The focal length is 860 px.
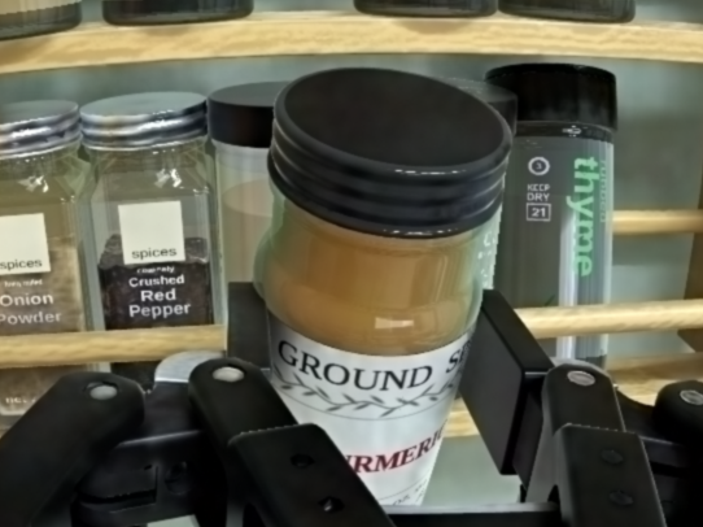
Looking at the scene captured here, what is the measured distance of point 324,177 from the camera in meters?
0.14

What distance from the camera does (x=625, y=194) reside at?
1.154 feet

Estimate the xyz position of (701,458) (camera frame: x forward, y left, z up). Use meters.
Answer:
(0.132, -0.058, -0.031)

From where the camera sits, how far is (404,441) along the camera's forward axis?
16.8 centimetres

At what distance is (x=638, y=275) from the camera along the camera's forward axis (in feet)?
1.20

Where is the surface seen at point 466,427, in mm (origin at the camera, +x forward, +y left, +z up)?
(298, -41, -57)

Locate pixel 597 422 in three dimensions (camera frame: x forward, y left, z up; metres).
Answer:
(0.122, -0.037, -0.023)

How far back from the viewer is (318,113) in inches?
5.73

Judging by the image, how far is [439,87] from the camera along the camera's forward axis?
0.16 m

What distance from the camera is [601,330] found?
27.0cm

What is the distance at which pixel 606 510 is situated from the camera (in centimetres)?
9.5

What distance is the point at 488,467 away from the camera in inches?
15.29
